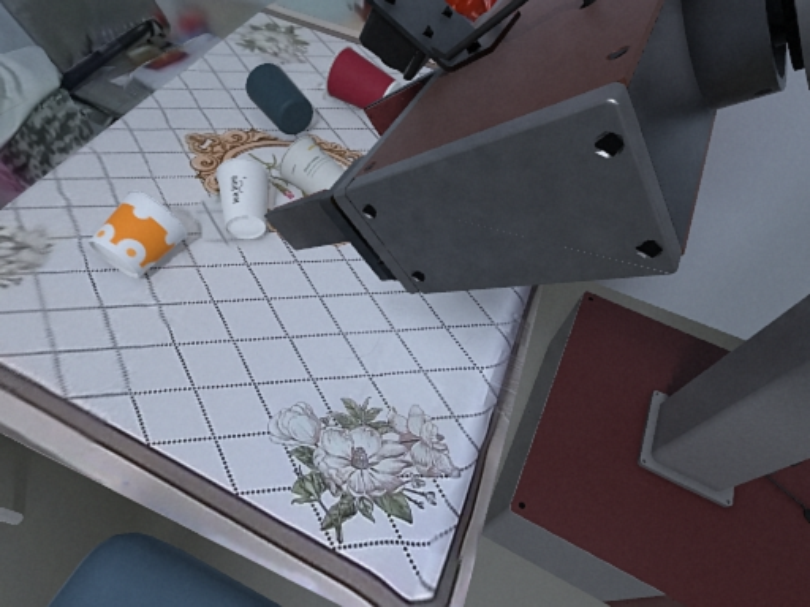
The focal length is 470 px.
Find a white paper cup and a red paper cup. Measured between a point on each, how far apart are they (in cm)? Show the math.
White paper cup: pixel (239, 206), depth: about 59.7 cm
Red paper cup: pixel (358, 81), depth: about 76.8 cm
Difference in the image plane: about 27.5 cm
Depth difference = 76.8 - 59.7 = 17.1 cm
Distance = sqrt(difference in the image plane^2 + depth difference^2) = sqrt(27.5^2 + 17.1^2) = 32.4 cm
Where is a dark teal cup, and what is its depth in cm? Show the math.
Position in the image: (271, 94)
Edge pixels: (253, 69), (305, 127)
Size in the image = sqrt((305 - 253)^2 + (127 - 69)^2) = 78 px
Physical size: about 11.9 cm
Depth = focal length * physical size / size in the image = 470 * 11.9 / 78 = 71.7 cm
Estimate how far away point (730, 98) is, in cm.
12.4
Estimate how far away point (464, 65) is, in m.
0.156
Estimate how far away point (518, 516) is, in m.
0.852
